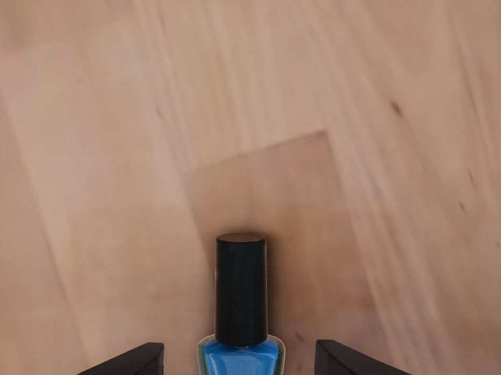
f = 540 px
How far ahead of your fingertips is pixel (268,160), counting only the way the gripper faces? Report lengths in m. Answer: Approximately 0.049 m.
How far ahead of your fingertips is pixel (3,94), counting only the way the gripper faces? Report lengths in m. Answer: Approximately 0.052 m.
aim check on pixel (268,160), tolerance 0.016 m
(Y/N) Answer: N
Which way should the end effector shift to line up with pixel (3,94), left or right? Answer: Hmm, left.
